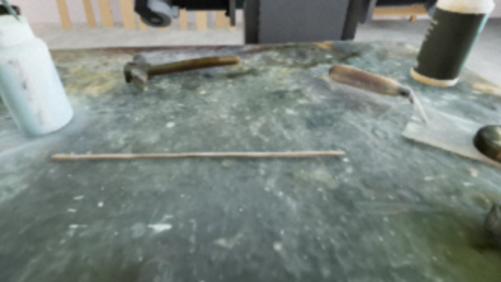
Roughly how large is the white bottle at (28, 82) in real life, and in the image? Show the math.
Physical span: about 11.7 cm
Edge pixels: (10, 46), (52, 130)
Span in pixels = sqrt((52 - 10)^2 + (130 - 46)^2) = 94 px
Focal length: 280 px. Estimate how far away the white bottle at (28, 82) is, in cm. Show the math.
Depth = focal length * physical span / span in pixels = 280 * 11.7 / 94 = 34.9 cm
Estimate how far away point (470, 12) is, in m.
0.402
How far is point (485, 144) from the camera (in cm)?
32.2
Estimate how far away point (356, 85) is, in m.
0.406
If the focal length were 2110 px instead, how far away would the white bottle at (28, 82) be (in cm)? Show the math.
Depth = focal length * physical span / span in pixels = 2110 * 11.7 / 94 = 262.6 cm
